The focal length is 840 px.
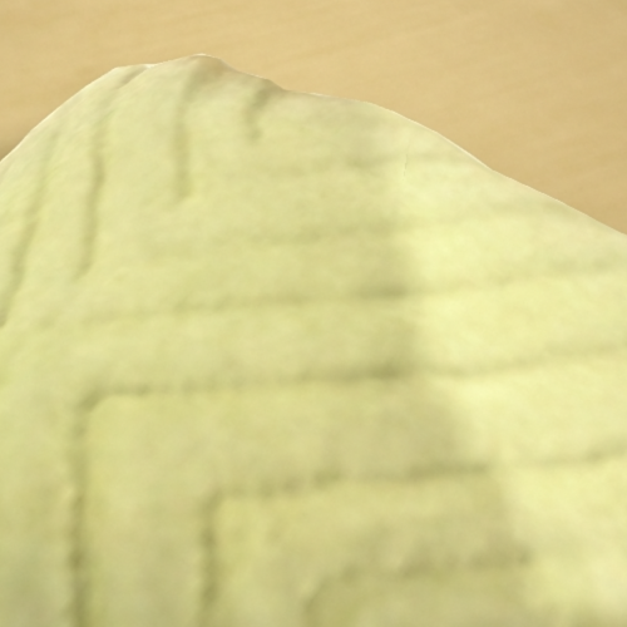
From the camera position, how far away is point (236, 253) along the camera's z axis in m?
0.093

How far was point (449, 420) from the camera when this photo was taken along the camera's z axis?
82 mm

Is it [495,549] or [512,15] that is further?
[512,15]

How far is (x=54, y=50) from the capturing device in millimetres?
198

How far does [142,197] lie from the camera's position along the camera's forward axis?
101 mm

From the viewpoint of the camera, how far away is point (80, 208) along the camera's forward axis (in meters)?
0.102

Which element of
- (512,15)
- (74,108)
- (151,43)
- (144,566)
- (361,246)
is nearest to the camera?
(144,566)

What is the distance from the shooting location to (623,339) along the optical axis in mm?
87

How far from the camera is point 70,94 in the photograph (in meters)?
0.189

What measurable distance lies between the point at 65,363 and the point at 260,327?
2.0 centimetres

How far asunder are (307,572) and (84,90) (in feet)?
0.286

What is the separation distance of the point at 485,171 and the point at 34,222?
0.055 metres

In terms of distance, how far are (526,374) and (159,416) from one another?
0.120 feet

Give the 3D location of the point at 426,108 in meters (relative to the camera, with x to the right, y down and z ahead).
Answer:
(0.026, -0.048, 0.198)

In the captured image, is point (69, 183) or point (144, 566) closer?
point (144, 566)

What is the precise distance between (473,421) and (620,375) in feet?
0.052

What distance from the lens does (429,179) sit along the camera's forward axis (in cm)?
9.9

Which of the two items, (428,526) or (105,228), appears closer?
(428,526)

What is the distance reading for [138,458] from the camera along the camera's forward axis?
3.00 inches

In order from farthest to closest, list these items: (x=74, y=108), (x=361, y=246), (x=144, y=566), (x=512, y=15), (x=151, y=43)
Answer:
(x=512, y=15) → (x=151, y=43) → (x=74, y=108) → (x=361, y=246) → (x=144, y=566)

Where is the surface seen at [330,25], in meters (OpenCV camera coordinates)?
(0.004, -0.072, 0.214)

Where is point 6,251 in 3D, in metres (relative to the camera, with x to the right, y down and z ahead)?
(-0.036, -0.007, 0.098)

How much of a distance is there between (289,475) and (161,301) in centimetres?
2.5
